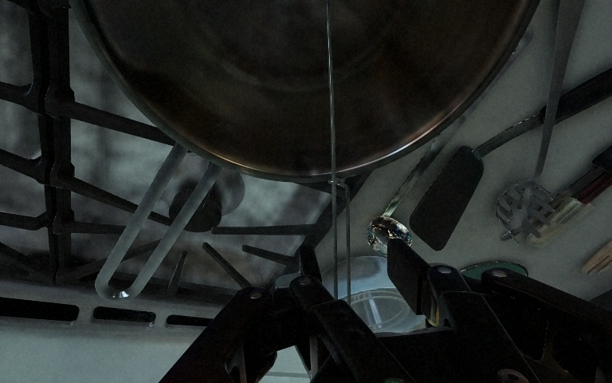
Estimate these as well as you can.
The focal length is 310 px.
**Question:** does the scraper near (565, 210) fall within 190 mm of gripper tips
Answer yes or no.
**Answer:** No

**Question:** Tell me the gap between the fingertips and the dark-handled utensil near (606, 155).
**Answer:** 396 mm

**Question:** What lateral offset do the fingertips have to make up to be aligned with the surface at (490, 143)?
**Answer:** 201 mm right

**Question:** How far off is the black spatula near (468, 163) from whoever took this picture?
**Answer:** 359 mm

**Question:** what sideways move puts the gripper in line with the pasta server near (566, 25)?
**Answer:** 206 mm right

**Question:** Compute the up-down displacement of the pasta server near (566, 25) from the gripper's pointing axis in the gripper's frame.
**Answer:** 151 mm up

**Question:** Report the distance the surface at (172, 97) lies ahead of the fingertips along the gripper's heading.
**Answer:** 9 mm

